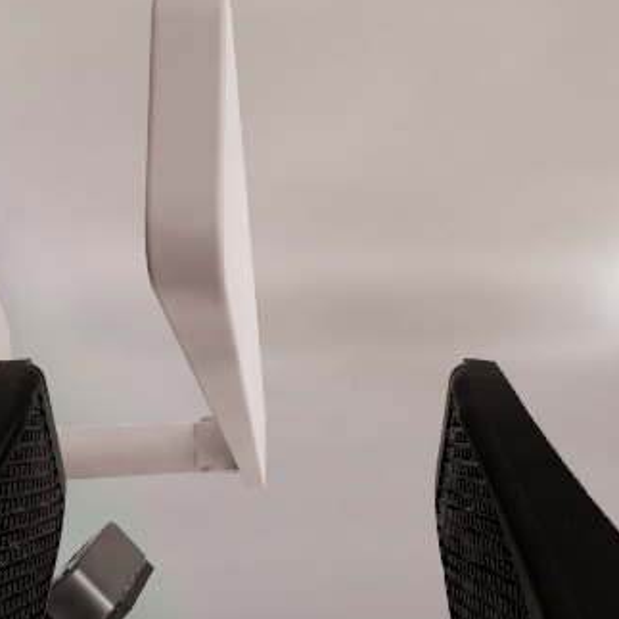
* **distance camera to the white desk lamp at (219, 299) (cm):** 11.0
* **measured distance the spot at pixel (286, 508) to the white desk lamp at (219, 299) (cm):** 142.7
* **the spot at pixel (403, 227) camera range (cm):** 97.8
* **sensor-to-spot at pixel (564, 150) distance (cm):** 89.9
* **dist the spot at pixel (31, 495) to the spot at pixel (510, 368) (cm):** 112.8
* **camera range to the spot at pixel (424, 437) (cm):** 133.0
